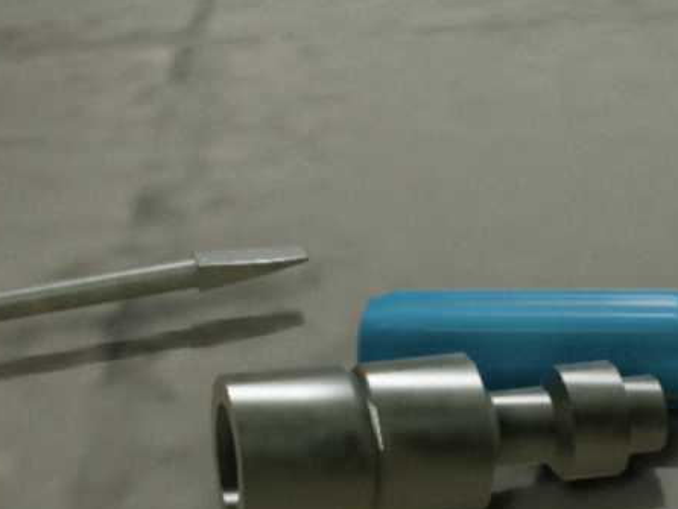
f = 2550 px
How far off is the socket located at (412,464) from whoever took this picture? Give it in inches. 15.0 inches
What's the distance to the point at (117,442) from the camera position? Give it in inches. 16.7 inches
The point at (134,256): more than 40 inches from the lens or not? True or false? false
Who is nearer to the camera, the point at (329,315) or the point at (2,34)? the point at (329,315)
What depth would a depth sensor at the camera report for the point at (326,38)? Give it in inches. 22.3 inches
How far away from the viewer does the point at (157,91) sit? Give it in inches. 21.6 inches
